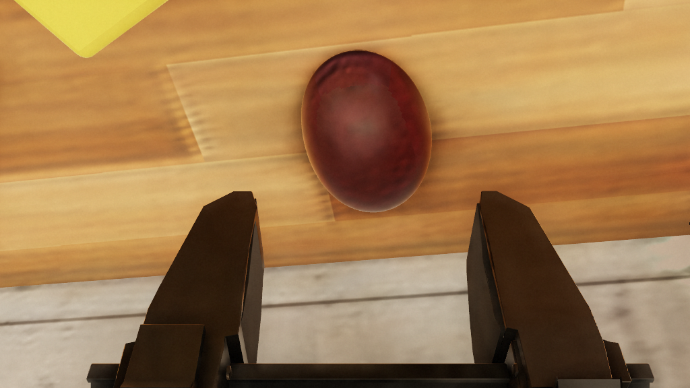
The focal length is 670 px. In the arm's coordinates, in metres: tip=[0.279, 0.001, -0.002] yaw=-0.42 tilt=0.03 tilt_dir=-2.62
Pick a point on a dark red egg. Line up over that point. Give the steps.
Dark red egg: at (366, 100)
Spot straight below the gripper: (364, 176)
Error right in the image ≈ -0.001 m
Error up in the image ≈ 0.018 m
Image right, in the arm's axes = (cos(yaw), sin(yaw)) = (cos(-0.42), sin(-0.42)) = (0.913, -0.408)
Image up, in the arm's axes = (-sin(yaw), cos(yaw)) = (0.408, 0.913)
Move = error right × image right + error up × image up = -0.001 × (0.913, -0.408) + 0.018 × (0.408, 0.913) = (0.006, 0.017) m
Target = tip + move = (0.279, 0.001) + (0.006, 0.017) = (0.285, 0.018) m
Length of the move = √(0.006² + 0.017²) = 0.018 m
Lined up before the move (within 0.02 m)? 0.018 < 0.02, so yes
